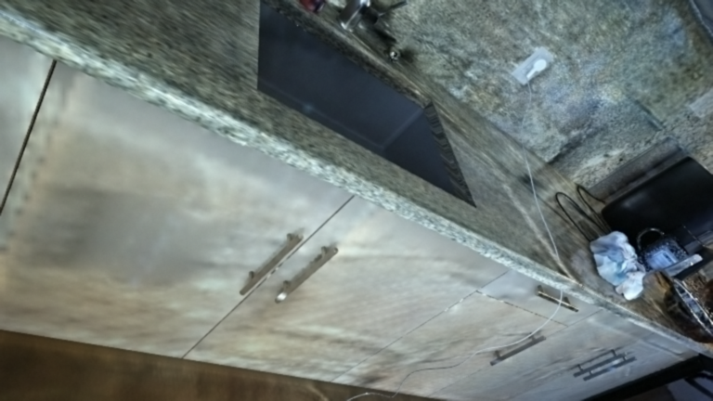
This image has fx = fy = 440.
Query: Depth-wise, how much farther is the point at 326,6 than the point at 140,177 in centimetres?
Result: ~40.2cm
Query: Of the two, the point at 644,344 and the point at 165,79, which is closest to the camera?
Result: the point at 165,79
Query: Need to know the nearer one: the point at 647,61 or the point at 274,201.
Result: the point at 274,201
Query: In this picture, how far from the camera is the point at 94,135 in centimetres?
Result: ~60.2cm
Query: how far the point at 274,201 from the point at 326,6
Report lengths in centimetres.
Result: ~57.5cm
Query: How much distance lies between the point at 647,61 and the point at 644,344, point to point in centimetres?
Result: ~93.0cm
